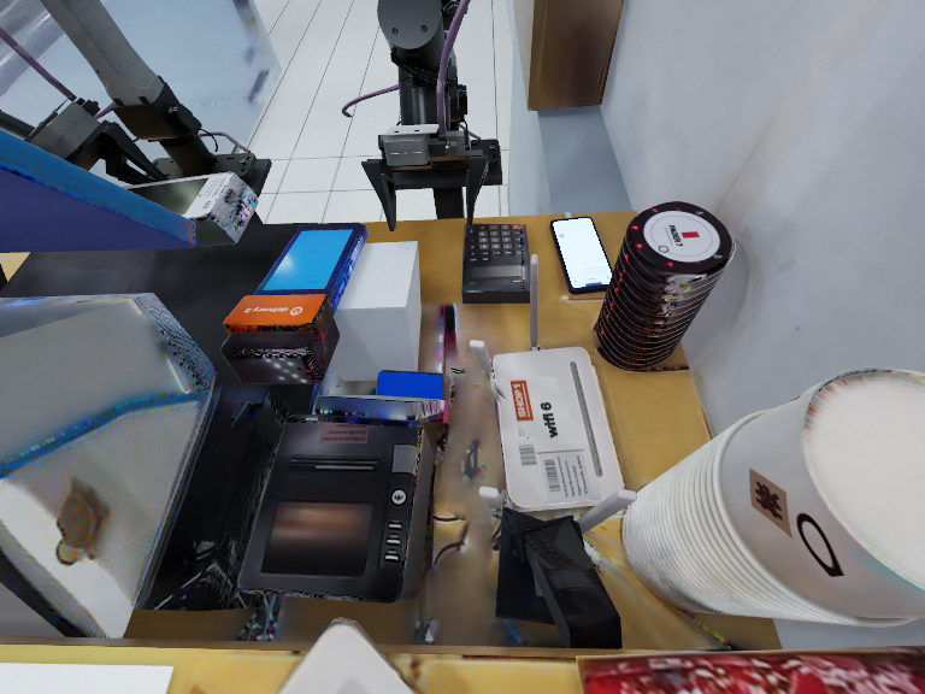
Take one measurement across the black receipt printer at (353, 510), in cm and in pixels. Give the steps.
True size ≈ 15.7 cm
Edge pixels: (261, 502), (427, 517)
Size in the image = √((427 - 261)² + (517 - 502)²) = 167 px
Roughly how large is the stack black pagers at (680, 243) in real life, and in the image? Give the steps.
True size ≈ 9.8 cm
Edge pixels: (646, 209), (713, 275)
Size in the image = √((713 - 646)² + (275 - 209)²) = 94 px
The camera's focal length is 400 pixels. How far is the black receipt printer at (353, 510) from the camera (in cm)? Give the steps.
Depth = focal length · true size / size in the image = 400 · 15.7 / 167 = 37.6 cm
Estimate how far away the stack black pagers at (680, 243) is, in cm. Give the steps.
Depth = focal length · true size / size in the image = 400 · 9.8 / 94 = 41.7 cm
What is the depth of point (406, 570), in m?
0.34
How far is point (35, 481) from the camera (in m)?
0.27
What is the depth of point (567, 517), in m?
0.39
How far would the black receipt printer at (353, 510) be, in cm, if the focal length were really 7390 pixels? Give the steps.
Depth = focal length · true size / size in the image = 7390 · 15.7 / 167 = 694.7 cm
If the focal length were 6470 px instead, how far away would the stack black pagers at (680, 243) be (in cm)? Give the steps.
Depth = focal length · true size / size in the image = 6470 · 9.8 / 94 = 674.5 cm
